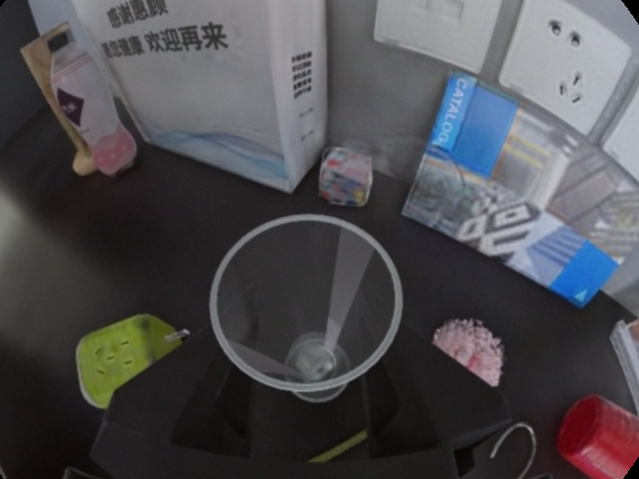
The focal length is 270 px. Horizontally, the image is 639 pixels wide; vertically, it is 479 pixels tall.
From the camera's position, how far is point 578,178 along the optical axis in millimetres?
151

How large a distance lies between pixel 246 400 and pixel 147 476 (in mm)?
59

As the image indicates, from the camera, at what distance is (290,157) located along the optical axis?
0.235 metres

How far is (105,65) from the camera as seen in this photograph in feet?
0.649

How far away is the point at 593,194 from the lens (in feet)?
0.483

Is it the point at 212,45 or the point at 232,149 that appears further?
the point at 232,149

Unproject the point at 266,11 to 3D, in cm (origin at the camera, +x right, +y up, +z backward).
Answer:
(-3.0, 13.4, -11.6)

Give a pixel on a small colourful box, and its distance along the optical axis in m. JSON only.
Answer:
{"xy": [347, 185], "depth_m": 0.235}

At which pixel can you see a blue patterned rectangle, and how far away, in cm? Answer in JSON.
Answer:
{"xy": [574, 205], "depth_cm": 16.3}

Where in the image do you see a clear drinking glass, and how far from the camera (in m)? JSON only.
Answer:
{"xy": [273, 308], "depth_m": 0.102}

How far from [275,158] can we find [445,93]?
15.6 cm

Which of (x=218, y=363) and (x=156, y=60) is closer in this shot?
(x=218, y=363)

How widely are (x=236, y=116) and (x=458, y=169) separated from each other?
193 mm

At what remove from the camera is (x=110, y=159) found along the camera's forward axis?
0.847ft

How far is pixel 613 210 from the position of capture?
139 mm

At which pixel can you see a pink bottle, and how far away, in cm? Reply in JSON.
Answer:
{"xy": [87, 110], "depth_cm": 19.6}

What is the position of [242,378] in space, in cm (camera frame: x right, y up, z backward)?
(-2.9, -5.2, -8.9)

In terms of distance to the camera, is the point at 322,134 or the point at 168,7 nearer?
the point at 168,7

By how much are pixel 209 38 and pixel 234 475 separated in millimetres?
215

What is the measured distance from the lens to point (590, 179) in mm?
144

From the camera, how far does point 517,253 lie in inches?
8.50
